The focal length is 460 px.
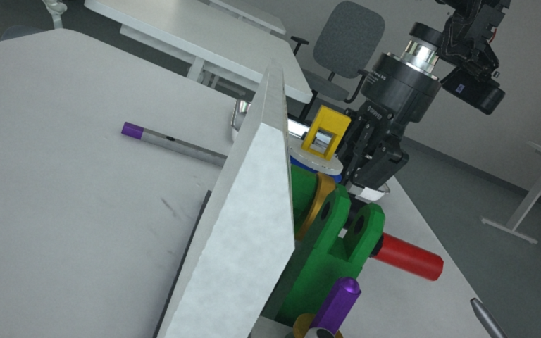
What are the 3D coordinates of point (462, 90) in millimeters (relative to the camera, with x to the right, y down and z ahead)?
(215, -88, 517)

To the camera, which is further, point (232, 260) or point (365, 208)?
point (365, 208)

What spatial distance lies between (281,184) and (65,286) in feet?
0.549

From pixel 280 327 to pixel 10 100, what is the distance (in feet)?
1.168

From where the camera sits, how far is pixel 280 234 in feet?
0.536

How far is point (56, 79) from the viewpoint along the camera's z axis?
20.87 inches

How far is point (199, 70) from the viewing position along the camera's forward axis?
1.156 meters

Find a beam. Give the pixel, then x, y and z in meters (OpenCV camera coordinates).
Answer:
(139,135), at (-0.134, -0.034, 0.473)

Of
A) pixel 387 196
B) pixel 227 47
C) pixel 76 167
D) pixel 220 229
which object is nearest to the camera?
pixel 220 229

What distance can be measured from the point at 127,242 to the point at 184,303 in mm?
156

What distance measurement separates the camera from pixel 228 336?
0.591ft

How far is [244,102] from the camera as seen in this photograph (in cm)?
72.8

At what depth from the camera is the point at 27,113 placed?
0.424 metres

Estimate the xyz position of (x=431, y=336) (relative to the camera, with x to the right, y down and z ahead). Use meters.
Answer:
(0.132, 0.137, 0.376)

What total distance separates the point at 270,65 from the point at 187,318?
0.152m

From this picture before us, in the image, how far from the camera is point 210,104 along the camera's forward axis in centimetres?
70.8

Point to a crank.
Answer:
(404, 250)

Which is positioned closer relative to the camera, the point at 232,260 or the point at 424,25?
the point at 232,260

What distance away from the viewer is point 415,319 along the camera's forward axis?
39.1 centimetres
